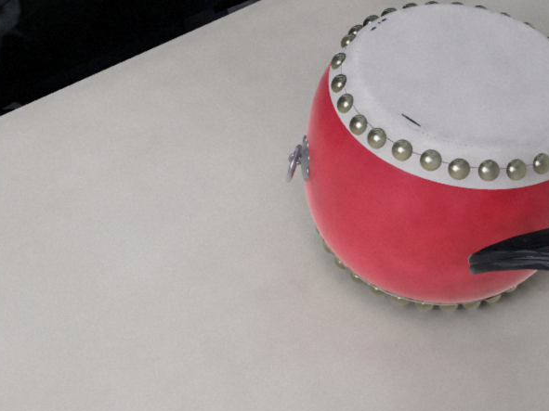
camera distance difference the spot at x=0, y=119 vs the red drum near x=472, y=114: 137 mm
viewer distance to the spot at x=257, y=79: 531 mm
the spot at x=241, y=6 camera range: 1867 mm
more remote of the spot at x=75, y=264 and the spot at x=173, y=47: The spot at x=173, y=47
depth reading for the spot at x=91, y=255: 430 mm
